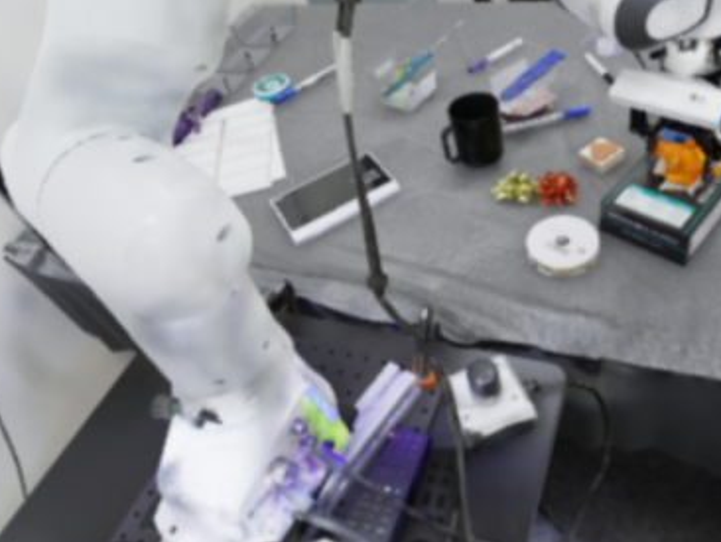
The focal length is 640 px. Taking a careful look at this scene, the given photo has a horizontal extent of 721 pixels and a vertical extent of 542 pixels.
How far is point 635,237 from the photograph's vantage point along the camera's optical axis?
0.839 metres

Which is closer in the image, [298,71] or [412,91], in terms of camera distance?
[412,91]

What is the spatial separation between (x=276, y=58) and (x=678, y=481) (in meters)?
1.297

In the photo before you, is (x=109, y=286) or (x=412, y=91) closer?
(x=109, y=286)

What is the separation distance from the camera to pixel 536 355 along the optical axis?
0.801 metres

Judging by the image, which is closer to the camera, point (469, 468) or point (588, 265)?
point (469, 468)

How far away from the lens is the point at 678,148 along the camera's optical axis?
0.850m

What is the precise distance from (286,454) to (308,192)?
0.540 meters

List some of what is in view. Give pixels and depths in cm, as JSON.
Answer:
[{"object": "dark box", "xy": [649, 223], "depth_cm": 80.3}]

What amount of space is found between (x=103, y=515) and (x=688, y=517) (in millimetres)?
1091

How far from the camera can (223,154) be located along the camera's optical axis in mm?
1269

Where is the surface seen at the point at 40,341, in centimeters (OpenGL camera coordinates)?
(-60.8, -13.4, -133.0)

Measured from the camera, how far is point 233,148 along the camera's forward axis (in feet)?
4.181

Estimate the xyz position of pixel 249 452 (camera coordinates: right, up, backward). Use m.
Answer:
(-0.101, -0.169, -0.626)

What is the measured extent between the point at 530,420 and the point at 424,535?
0.165 metres

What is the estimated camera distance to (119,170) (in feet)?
1.432

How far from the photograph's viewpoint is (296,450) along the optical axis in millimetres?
671

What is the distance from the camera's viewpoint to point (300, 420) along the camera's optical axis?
2.159ft
